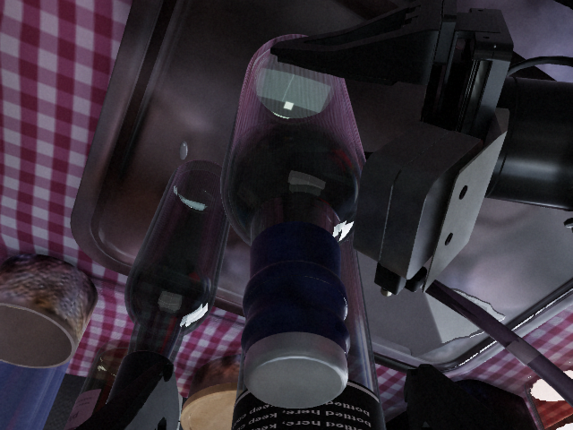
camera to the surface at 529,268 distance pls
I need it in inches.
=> 14.3 in.
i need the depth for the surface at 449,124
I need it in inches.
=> 7.0 in.
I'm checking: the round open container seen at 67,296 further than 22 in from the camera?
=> No.
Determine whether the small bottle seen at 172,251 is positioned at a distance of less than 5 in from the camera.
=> No.
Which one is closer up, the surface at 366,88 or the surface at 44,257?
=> The surface at 366,88.
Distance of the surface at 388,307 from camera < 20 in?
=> Yes.
